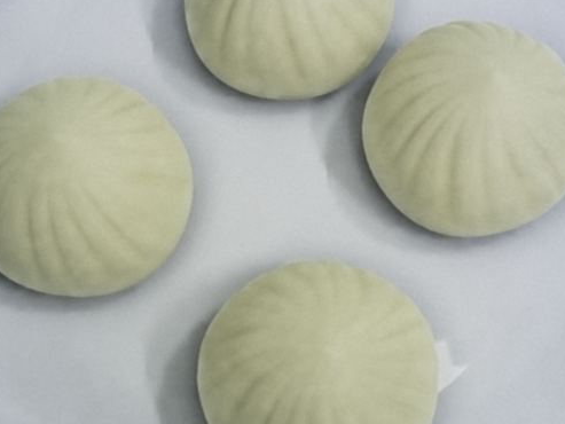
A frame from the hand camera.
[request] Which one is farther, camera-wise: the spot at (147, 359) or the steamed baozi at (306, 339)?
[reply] spot at (147, 359)
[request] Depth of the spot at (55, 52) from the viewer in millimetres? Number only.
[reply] 355
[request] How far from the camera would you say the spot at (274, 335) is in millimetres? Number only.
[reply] 268
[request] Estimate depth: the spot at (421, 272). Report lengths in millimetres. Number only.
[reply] 325
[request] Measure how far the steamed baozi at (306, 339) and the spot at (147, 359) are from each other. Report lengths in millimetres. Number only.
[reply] 75
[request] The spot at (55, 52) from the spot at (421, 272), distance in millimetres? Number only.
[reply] 163
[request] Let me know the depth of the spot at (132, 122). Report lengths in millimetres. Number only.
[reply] 300
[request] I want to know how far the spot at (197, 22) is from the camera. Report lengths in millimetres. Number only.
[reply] 332
